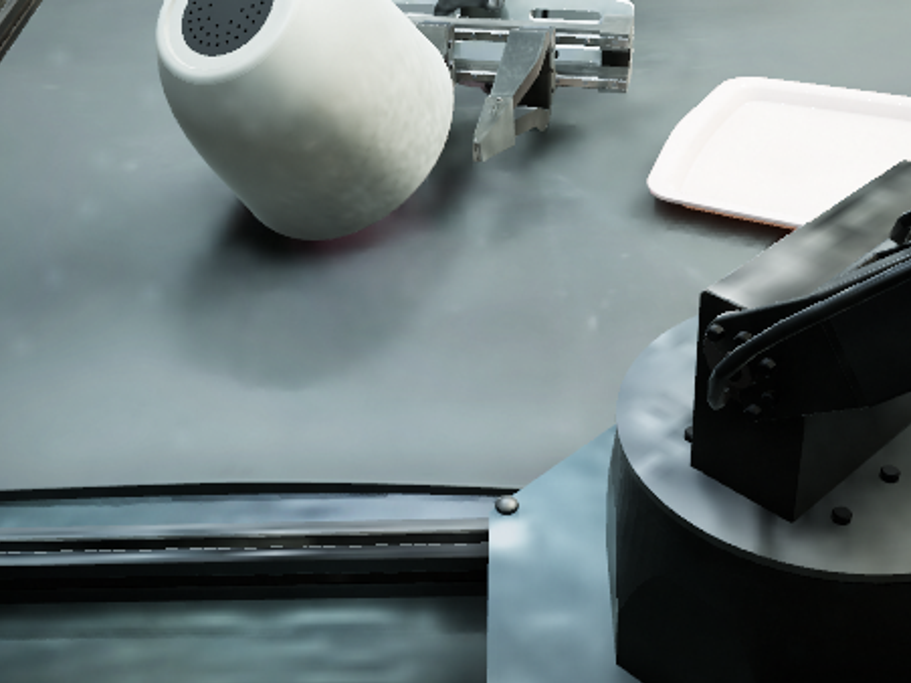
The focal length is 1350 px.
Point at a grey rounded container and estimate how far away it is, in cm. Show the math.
Pixel: (299, 150)
Endpoints: (175, 120), (449, 120)
Apparent size = 449 - 175 = 274 px
Real size ≈ 13.1 cm
Distance = focal length * real size / apparent size = 1350 * 13.1 / 274 = 64.5 cm
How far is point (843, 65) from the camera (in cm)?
78.7
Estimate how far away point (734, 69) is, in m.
0.793
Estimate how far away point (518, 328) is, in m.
0.599
